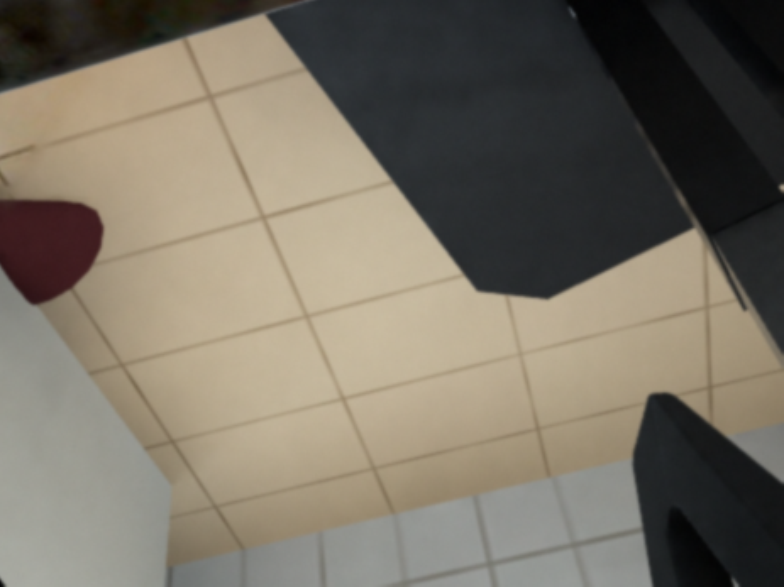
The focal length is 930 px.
lateral correction for the point at (x=11, y=58):
2.4 in to the left.
required lateral move for the point at (x=180, y=24):
Left.
gripper advance needed to reach the point at (x=180, y=24):
3.4 in.
axial distance tip to the point at (x=11, y=58):
3.3 in.
